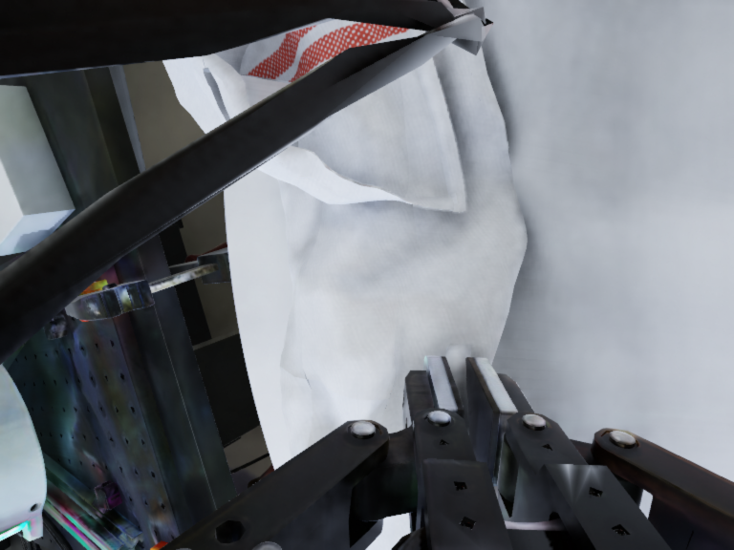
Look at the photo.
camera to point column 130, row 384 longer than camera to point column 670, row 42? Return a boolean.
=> true
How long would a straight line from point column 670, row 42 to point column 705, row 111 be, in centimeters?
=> 2.6 cm
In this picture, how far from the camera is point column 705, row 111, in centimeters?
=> 17.2 cm
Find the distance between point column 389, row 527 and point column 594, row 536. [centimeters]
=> 11.5 cm
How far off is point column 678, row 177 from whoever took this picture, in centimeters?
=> 18.0 cm
